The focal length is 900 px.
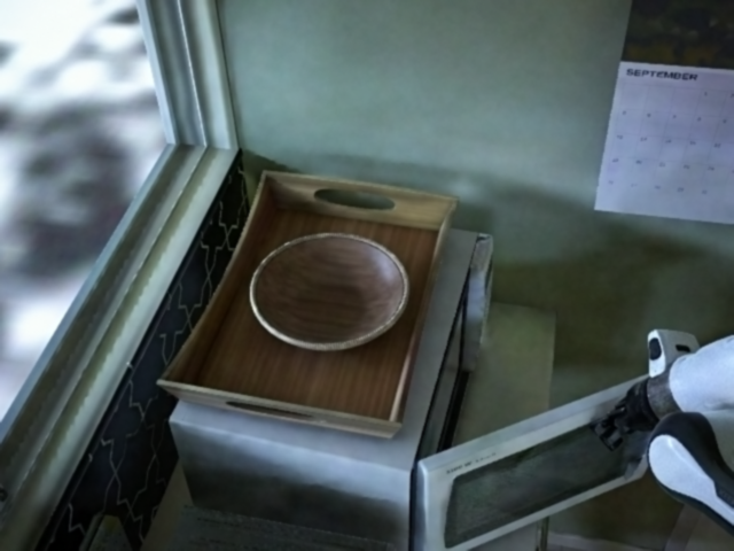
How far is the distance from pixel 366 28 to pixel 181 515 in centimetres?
82.7

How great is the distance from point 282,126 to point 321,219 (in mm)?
204

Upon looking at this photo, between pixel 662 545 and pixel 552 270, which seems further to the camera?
pixel 662 545

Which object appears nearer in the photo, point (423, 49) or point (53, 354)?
point (53, 354)

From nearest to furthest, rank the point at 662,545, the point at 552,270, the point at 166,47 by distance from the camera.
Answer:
the point at 166,47
the point at 552,270
the point at 662,545

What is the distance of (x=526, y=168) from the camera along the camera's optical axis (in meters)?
1.636

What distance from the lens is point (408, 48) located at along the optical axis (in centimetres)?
151.4

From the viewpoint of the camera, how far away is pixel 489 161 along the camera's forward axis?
164.3cm

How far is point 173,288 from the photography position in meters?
1.500

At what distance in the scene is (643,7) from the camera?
136.2 centimetres

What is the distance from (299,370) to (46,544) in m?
0.430

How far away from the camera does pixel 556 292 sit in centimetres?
184.0

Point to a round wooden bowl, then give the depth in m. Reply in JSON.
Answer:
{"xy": [330, 299], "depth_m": 1.476}

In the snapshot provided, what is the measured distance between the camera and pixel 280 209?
1.651 m

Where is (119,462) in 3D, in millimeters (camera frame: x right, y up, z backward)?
(-379, -286, -1386)

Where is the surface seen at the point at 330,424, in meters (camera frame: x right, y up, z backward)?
(-0.051, -0.212, -1.286)

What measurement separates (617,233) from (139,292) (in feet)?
2.881

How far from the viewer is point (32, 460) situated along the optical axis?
1.258 m
